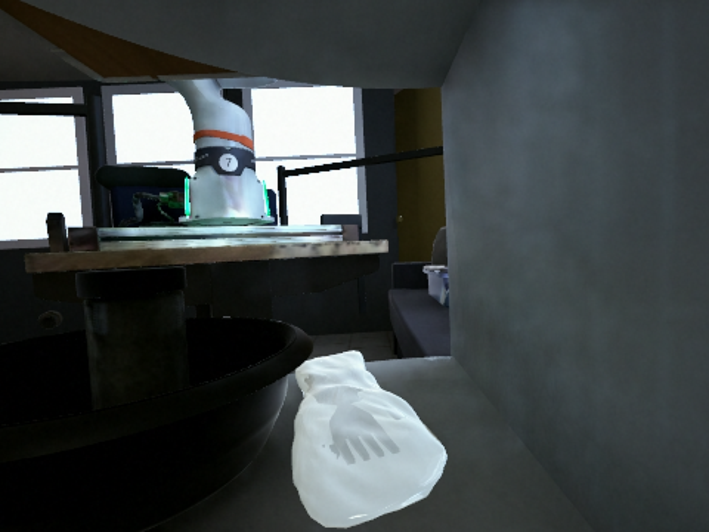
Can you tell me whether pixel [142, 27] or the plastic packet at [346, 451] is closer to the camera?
the plastic packet at [346, 451]
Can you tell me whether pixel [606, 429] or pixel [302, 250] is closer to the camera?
pixel [606, 429]
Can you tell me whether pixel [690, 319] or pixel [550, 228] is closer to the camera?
pixel [690, 319]
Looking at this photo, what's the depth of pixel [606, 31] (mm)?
101 millimeters
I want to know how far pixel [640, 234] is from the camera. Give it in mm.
91 millimeters
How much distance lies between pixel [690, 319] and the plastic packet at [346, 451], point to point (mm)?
128 millimeters
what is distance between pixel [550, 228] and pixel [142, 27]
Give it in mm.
257 millimeters
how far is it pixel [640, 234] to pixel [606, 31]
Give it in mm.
60 millimeters
